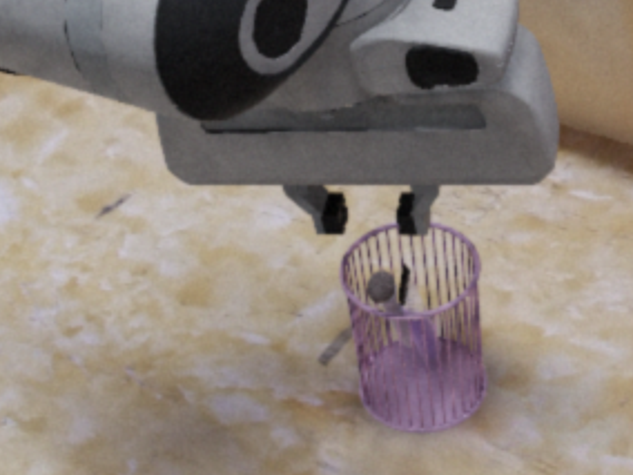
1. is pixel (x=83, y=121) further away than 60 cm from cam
yes
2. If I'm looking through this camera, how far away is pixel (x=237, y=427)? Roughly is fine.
83 cm
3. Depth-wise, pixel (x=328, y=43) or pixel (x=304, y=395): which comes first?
pixel (x=328, y=43)
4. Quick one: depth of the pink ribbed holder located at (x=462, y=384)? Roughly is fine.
79 cm
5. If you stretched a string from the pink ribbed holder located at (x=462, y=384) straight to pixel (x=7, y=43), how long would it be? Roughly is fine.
36 cm
